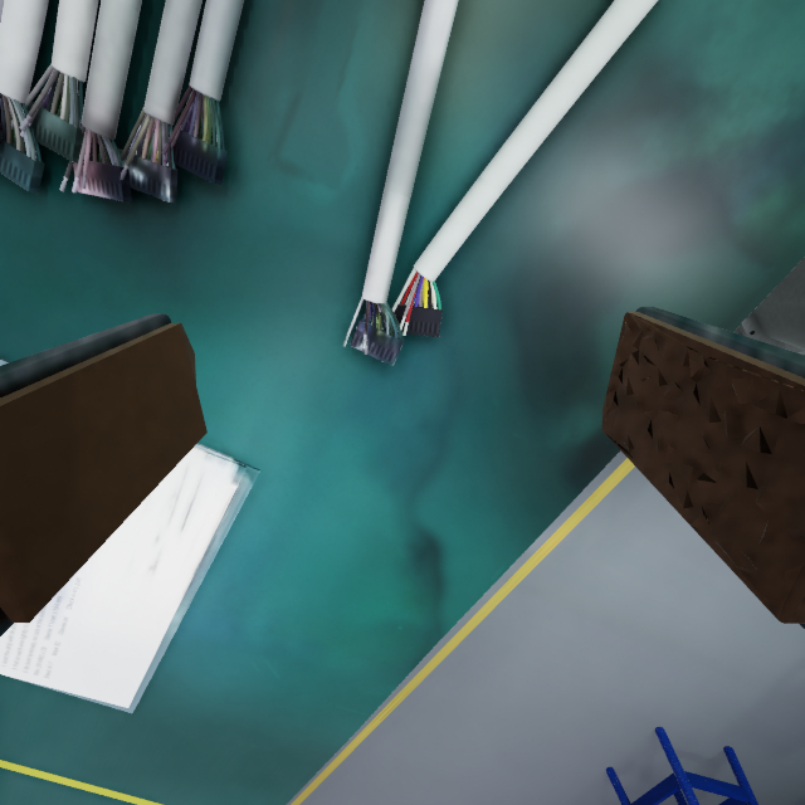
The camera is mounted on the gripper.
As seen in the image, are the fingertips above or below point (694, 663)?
The fingertips appear above point (694, 663) in the image.
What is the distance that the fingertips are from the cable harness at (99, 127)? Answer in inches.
Something like 7.4 inches.
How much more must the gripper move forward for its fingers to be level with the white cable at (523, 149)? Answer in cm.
That'd be 12.2 centimeters.
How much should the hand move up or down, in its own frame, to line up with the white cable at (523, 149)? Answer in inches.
Shift 2.2 inches up.
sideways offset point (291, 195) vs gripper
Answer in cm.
From here, 5.3 centimeters to the left.
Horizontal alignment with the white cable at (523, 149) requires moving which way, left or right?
right
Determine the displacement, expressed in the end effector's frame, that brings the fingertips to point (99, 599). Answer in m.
You'd move 0.226 meters to the left, 0.229 meters down and 0.138 meters forward.
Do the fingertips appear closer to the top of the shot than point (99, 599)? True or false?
True.
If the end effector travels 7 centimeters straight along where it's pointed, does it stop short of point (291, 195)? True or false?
True.
